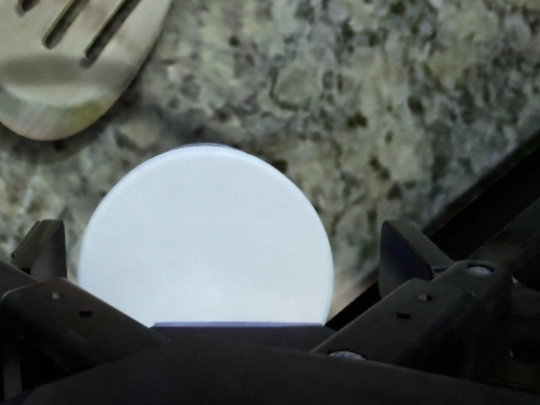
### What advance is still needed to bring the fingertips level with the slotted wooden spatula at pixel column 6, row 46? I need it in centimetres. Return JSON.
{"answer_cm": 5.0}

### How far back from the lens is the spot at pixel column 506, row 91? I need it in centimetres. Return JSON.
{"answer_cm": 23.6}

### Do you know how far the fingertips are from the spot at pixel column 63, row 198? I need it in centimetres. Return JSON.
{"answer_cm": 7.8}

### how far left right up down to get on the slotted wooden spatula
I need it in centimetres. Return JSON. Count right and up as positive.
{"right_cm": -7.5, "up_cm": 5.5}

### Please give the horizontal and the vertical move that line up the jaws with the spot at pixel column 506, row 91. I need it in centimetres. Return JSON. Count right and up as positive.
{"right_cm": 11.0, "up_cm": 3.8}

